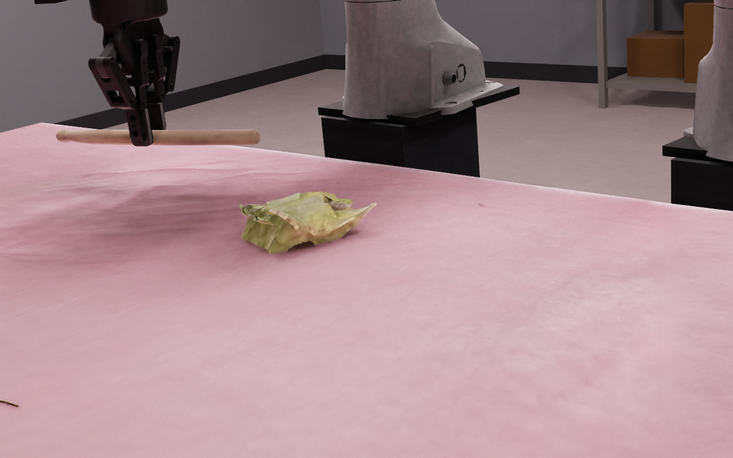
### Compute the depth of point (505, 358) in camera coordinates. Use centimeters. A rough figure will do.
Depth: 70 cm.

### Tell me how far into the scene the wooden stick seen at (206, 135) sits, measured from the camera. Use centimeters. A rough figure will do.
The camera is 114 cm from the wooden stick seen at (206, 135).

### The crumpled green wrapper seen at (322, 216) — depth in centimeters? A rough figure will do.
The depth is 95 cm.

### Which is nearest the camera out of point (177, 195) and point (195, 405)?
Pretty sure it's point (195, 405).

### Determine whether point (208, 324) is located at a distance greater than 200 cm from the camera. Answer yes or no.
No.

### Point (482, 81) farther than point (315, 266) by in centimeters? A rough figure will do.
60 cm.

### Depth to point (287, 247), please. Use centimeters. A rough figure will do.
The depth is 94 cm.

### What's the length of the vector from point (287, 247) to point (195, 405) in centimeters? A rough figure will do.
Best guess: 28 cm.

